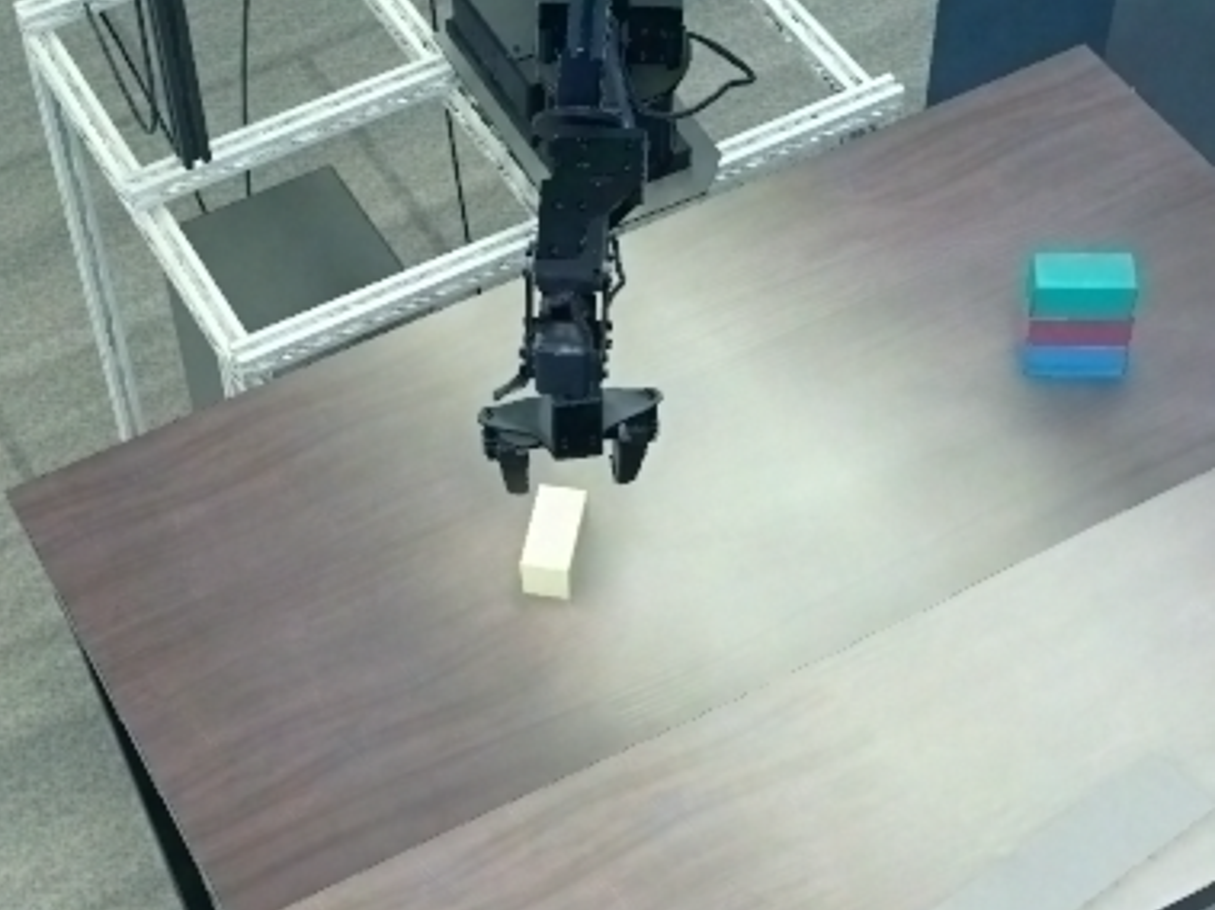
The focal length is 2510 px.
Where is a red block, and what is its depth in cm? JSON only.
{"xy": [1088, 338], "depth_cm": 150.9}
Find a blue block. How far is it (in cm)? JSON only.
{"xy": [1104, 357], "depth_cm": 152.3}
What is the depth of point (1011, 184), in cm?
164.3
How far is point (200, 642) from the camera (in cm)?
146.5
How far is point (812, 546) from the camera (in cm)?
147.5
